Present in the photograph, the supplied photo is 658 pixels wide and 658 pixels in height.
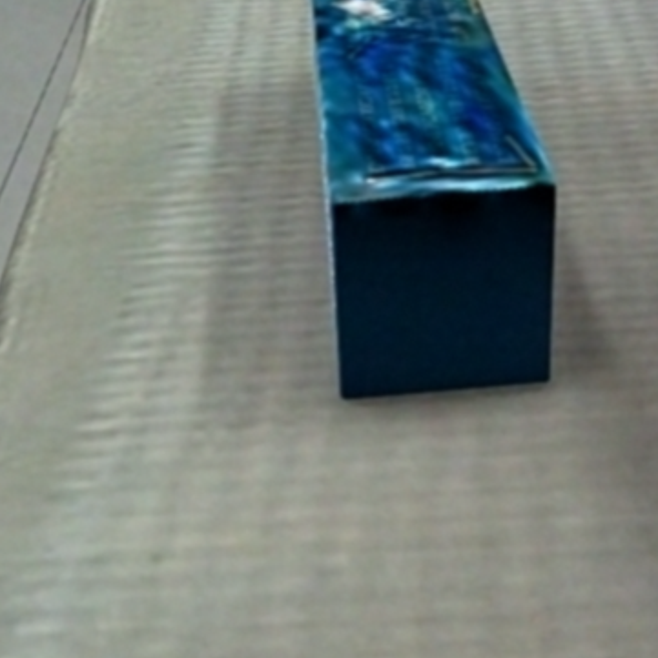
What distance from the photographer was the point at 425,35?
0.44m

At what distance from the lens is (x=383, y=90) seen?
407mm

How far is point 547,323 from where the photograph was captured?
0.37 m

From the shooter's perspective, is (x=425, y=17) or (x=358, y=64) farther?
(x=425, y=17)

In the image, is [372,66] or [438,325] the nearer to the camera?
[438,325]

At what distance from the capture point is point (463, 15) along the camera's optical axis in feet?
1.48

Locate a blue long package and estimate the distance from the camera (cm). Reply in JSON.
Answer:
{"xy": [483, 245], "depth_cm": 36.1}

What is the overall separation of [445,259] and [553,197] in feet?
0.09

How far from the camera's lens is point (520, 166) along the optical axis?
1.192 feet

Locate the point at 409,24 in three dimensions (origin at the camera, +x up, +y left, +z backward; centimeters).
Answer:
(8.4, -2.2, -44.8)

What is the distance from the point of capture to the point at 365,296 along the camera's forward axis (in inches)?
14.35

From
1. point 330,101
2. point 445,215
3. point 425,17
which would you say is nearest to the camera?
point 445,215

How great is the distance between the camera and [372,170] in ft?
1.20

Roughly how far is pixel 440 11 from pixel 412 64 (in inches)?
1.60

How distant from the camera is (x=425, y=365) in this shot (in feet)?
1.23

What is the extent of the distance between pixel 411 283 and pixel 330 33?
10.9cm

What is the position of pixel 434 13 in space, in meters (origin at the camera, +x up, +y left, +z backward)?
(0.088, -0.030, -0.454)
